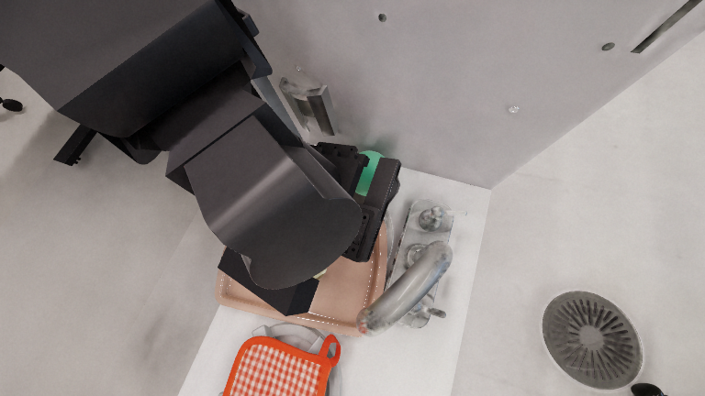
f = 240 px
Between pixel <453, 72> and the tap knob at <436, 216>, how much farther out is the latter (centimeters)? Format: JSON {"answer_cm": 8.0}
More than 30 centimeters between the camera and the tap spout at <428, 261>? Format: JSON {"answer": false}
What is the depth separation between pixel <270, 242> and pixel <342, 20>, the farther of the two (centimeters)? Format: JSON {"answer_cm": 7.9}
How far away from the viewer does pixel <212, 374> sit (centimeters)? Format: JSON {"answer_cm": 29.2}
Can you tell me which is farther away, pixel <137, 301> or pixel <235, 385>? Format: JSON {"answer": "pixel <137, 301>"}
